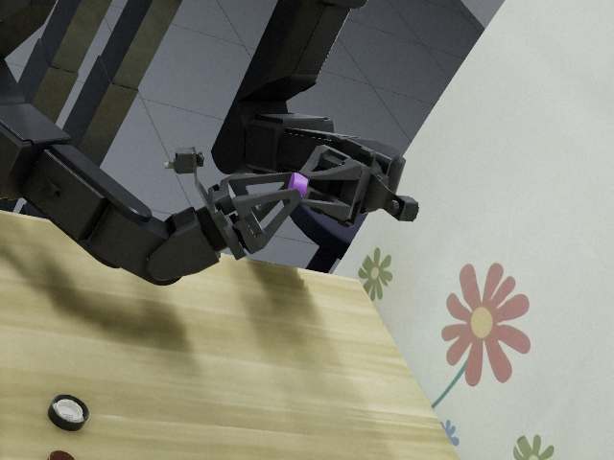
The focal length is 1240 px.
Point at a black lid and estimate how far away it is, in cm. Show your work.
Position in the image: (51, 410)
Edges: (50, 404), (85, 421)
Apparent size = sqrt((85 - 50)^2 + (421 - 404)^2) = 39 px
True size: about 4.2 cm
Distance = focal length * true size / apparent size = 1240 * 4.2 / 39 = 133.5 cm
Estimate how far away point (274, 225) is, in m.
1.438
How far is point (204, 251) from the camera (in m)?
1.444
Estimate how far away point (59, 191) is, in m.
1.458
